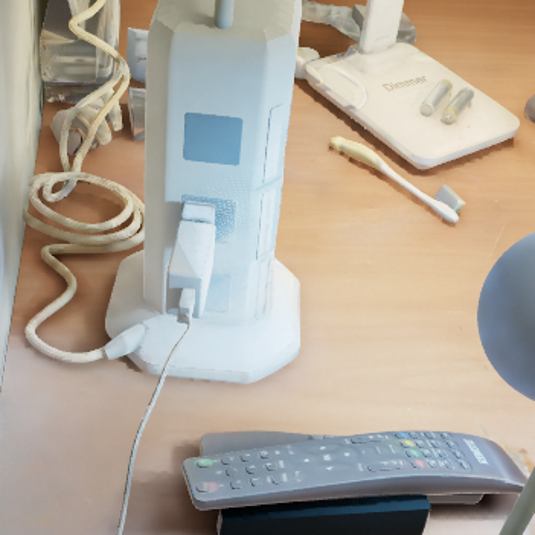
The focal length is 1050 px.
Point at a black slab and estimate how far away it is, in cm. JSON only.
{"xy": [410, 515], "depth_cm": 63.4}
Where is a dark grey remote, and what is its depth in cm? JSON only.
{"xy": [349, 474], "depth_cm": 62.2}
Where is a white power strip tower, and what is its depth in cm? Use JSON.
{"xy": [203, 34], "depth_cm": 59.1}
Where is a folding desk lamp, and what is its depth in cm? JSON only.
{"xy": [378, 84], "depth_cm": 98.5}
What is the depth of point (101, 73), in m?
0.950
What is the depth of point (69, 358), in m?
0.740
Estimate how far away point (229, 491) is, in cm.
61.6
